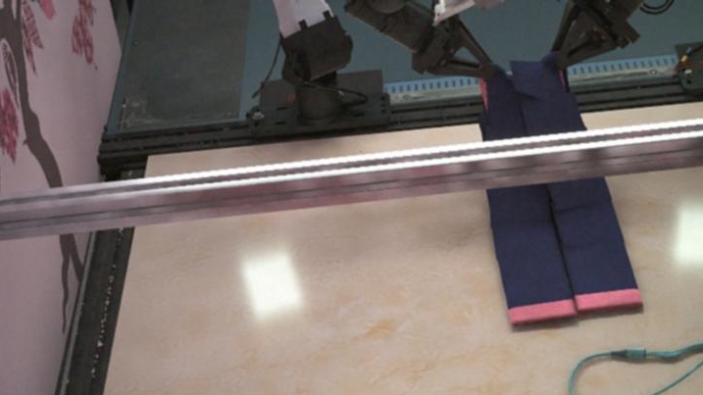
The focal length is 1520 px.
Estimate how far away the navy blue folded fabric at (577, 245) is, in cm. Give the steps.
Real size ~ 15.9 cm
Opposite edges: (496, 259), (623, 238)
Apparent size = sqrt((623 - 496)**2 + (259 - 238)**2) = 129 px
Depth = focal length * real size / apparent size = 1520 * 15.9 / 129 = 187.3 cm
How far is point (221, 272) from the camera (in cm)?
189.4
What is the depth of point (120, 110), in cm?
221.6
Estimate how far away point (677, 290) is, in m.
1.78
